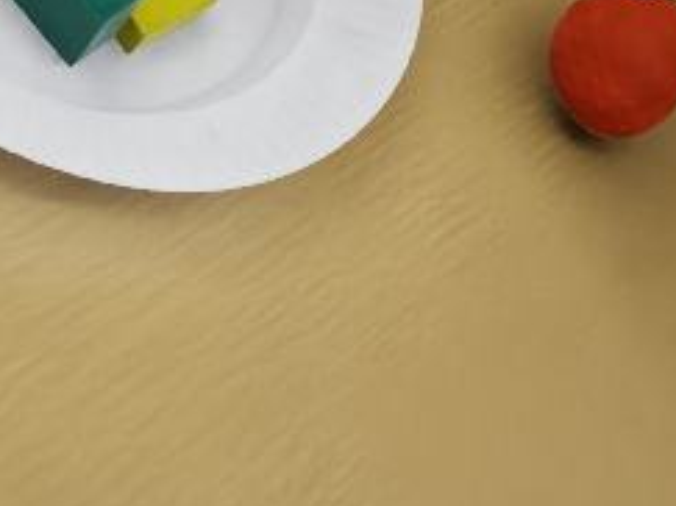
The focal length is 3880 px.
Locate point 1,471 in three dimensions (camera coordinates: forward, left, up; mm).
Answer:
(1025, 89, -58)

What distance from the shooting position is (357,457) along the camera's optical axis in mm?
1091

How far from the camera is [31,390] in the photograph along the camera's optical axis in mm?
1043

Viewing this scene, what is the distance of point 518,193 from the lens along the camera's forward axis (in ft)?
3.847

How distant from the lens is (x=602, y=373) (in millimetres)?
1155

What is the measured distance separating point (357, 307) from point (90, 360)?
0.312ft

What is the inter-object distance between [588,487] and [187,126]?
0.159 metres

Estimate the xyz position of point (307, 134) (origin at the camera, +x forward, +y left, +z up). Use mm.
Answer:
(1106, 9, 34)

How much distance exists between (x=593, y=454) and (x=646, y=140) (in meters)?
0.122

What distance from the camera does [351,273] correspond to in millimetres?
1122

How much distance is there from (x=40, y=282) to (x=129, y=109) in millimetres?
68

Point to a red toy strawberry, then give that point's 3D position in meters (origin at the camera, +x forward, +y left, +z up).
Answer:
(613, 82), at (1.168, -0.083, 0.051)

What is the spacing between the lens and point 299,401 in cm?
108.9

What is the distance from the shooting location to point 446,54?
3.887 feet

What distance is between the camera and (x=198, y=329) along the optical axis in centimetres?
108.3
